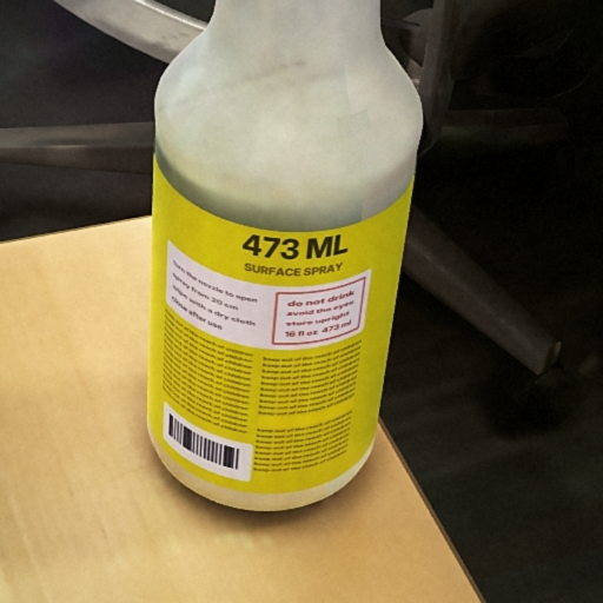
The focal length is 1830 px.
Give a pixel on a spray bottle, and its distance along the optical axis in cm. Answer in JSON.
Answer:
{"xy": [318, 271], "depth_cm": 45.6}

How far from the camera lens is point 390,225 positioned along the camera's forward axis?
462mm

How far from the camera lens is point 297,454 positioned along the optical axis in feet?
1.640

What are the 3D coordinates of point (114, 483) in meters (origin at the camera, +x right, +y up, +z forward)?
(-0.054, -0.052, 0.525)

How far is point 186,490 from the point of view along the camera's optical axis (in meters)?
0.525

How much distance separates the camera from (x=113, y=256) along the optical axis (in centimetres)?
60.0

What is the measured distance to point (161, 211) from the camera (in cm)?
46.7

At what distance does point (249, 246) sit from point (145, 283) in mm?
146

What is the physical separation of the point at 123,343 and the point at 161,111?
13.3 cm

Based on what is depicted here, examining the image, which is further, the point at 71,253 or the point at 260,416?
the point at 71,253

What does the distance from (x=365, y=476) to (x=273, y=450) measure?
4.7cm

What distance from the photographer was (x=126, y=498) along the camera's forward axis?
1.709ft

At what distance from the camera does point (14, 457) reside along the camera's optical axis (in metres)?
0.530

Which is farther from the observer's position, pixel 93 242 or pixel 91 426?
pixel 93 242

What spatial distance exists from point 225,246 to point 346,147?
41 millimetres

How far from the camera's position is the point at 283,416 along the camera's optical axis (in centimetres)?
48.9

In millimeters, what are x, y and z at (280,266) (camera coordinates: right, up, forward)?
(-5, 9, 454)

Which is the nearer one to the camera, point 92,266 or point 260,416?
point 260,416
